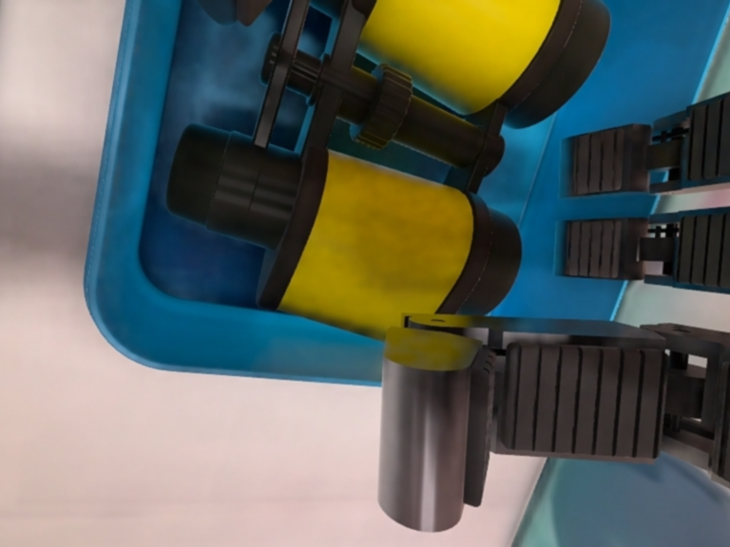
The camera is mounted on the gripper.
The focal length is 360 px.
Pixel (95,339) nearer to the lens than pixel (642,113)?
Answer:
yes
Determine the distance from pixel (707,253) to pixel (595,173).
Answer:
~41 mm
Pixel (10,453) vs pixel (618,518): is the first one nearer the camera?
Answer:
yes
Estimate the camera's range to pixel (707,253).
Answer:
~115 mm
